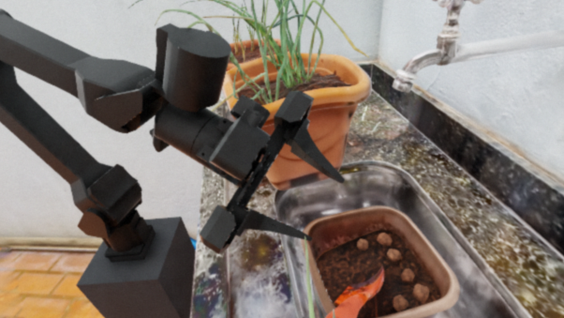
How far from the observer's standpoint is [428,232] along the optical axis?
58.4 cm

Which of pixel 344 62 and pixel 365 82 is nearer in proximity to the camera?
pixel 365 82

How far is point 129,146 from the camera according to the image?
1300 millimetres

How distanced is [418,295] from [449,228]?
5.84 inches

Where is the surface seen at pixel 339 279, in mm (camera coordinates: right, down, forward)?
(101, 209, 515)

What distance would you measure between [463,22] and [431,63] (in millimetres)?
362

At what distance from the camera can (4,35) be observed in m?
0.31

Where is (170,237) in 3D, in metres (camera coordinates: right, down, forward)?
(-0.209, 0.148, 0.555)

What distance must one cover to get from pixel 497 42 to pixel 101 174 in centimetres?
55.4

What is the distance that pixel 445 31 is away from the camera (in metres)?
0.32

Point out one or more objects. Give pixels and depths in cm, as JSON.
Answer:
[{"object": "orange square pot", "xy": [332, 115], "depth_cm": 51.0}, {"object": "metal tap", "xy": [435, 56], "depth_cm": 32.8}, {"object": "orange trowel", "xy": [348, 315], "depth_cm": 30.3}, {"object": "rectangular planter", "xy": [310, 298], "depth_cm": 21.9}]

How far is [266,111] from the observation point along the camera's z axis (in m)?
0.26

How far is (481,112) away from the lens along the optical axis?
580 mm

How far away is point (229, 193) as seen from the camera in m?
0.64

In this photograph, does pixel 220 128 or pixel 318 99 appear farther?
pixel 318 99

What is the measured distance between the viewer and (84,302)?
1.46 metres

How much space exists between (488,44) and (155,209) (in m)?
1.53

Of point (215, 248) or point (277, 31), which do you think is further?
point (277, 31)
